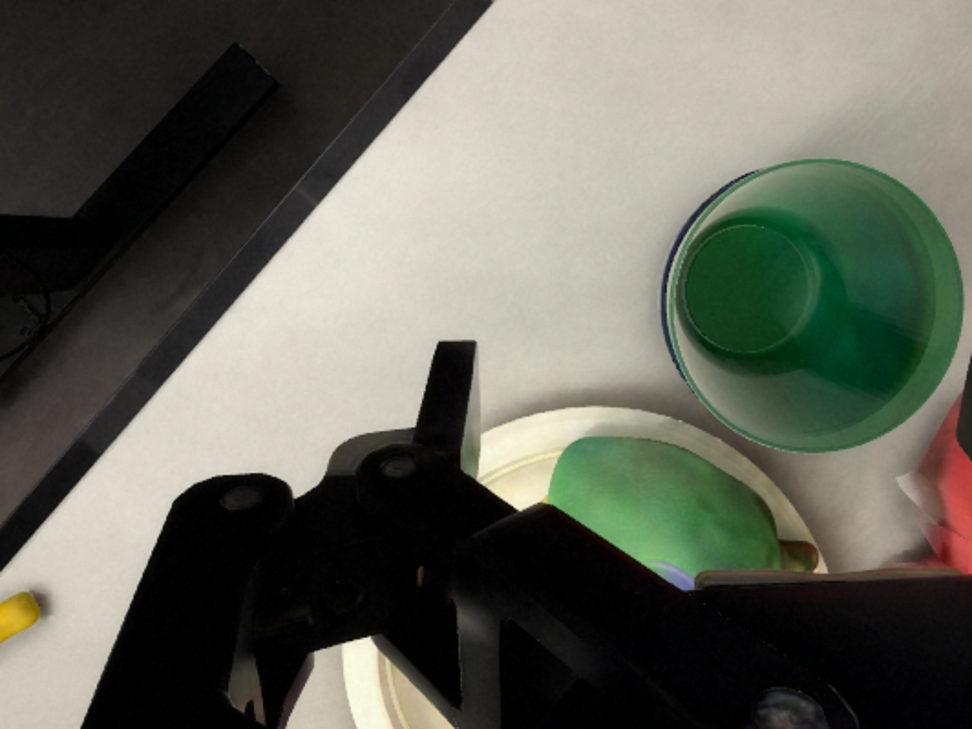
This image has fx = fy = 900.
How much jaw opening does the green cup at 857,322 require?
80 millimeters
